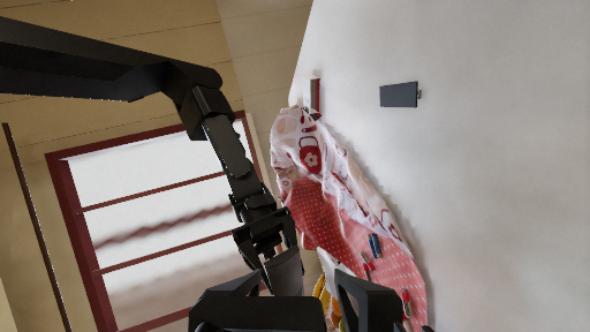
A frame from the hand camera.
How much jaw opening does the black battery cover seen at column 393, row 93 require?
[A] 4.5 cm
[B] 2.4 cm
[B] 2.4 cm

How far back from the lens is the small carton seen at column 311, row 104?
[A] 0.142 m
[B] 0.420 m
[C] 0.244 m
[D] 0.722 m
[B] 0.420 m

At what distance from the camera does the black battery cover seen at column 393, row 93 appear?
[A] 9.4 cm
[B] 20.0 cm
[B] 20.0 cm

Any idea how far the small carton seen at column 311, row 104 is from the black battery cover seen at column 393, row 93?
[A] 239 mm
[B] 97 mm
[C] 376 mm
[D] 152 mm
[A] 239 mm

